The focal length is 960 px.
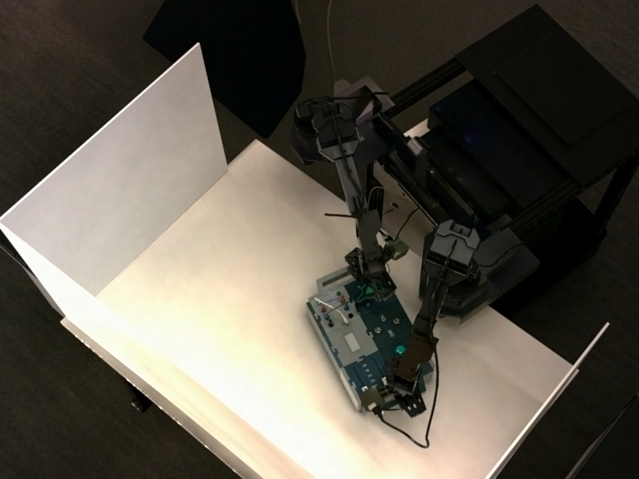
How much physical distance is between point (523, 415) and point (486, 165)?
2.349 feet

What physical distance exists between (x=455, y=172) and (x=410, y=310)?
1.456ft

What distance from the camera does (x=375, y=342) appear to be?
97.06 inches

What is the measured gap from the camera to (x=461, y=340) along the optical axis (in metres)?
2.55

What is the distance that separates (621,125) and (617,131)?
0.03 m

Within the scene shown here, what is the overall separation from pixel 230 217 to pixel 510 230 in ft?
2.55

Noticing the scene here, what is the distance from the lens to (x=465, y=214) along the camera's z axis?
2.51 m

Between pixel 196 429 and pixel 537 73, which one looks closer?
pixel 196 429

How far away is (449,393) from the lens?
248.4 cm

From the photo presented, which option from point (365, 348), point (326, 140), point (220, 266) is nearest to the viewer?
point (326, 140)

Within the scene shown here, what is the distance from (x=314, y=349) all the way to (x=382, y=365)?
0.28 metres

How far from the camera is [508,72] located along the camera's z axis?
2770 millimetres

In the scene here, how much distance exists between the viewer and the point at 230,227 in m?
2.71

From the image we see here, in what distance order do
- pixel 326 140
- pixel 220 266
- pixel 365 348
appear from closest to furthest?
pixel 326 140 < pixel 365 348 < pixel 220 266

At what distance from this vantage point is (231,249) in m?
2.68

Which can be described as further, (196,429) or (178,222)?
(178,222)

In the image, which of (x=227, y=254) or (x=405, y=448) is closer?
(x=405, y=448)

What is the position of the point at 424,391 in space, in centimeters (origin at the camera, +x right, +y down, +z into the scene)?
(26.2, 38.0, 240.5)

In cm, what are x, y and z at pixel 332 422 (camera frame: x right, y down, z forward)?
(3.4, 46.7, 246.0)

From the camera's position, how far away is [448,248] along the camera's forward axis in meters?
2.07

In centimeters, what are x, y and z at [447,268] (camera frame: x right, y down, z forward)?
(27.6, 6.3, 208.3)

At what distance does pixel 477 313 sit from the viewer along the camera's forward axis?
8.279 feet

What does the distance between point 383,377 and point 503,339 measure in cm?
35.9
